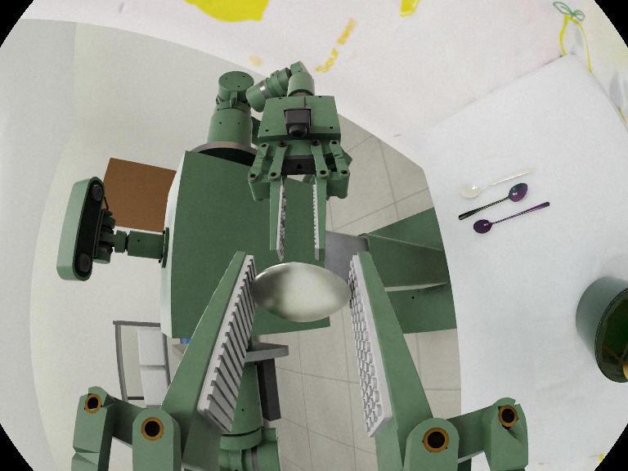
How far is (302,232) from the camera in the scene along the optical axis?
48.1 cm

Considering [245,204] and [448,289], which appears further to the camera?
[448,289]

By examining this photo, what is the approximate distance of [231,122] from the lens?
48.9 centimetres

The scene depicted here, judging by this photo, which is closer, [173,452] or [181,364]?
[173,452]

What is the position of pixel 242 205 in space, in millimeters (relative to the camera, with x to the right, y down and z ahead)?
(-121, -50, 413)

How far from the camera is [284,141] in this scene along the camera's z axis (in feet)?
0.82

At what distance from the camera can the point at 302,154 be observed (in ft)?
0.82

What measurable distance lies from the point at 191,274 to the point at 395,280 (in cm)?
52.5

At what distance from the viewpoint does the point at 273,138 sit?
26.1 cm

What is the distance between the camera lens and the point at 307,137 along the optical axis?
26.2 cm

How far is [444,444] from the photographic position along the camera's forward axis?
0.03 m

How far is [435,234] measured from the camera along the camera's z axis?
3.357 ft

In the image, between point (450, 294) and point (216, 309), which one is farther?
point (450, 294)

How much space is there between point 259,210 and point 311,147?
0.692 ft

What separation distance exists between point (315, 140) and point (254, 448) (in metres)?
0.49

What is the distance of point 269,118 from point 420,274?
692 mm

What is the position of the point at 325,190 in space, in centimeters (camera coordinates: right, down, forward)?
(1.0, -4.0, 22.4)

